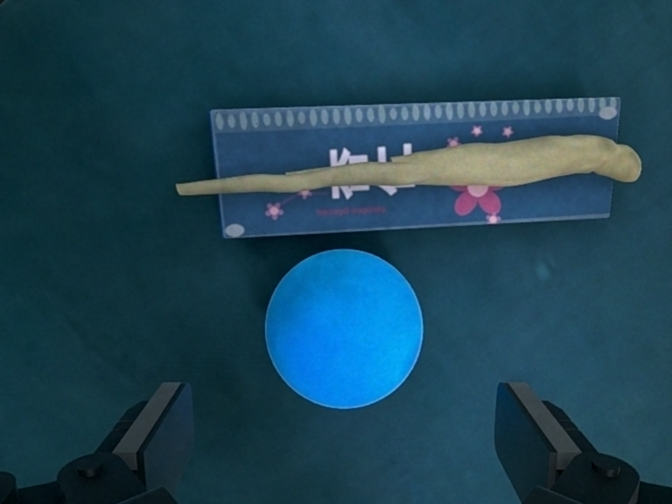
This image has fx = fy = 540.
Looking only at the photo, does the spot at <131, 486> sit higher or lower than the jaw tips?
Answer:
In the photo, the spot at <131, 486> appears lower than the jaw tips.
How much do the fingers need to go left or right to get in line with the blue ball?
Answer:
Something like 0.010 m to the right.
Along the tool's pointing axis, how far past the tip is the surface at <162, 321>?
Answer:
That'd be 0.087 m.
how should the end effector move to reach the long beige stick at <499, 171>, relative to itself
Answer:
Head 0.058 m to the right, 0.064 m up and 0.058 m forward.
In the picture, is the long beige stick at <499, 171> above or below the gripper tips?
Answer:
The long beige stick at <499, 171> appears above the gripper tips in the picture.
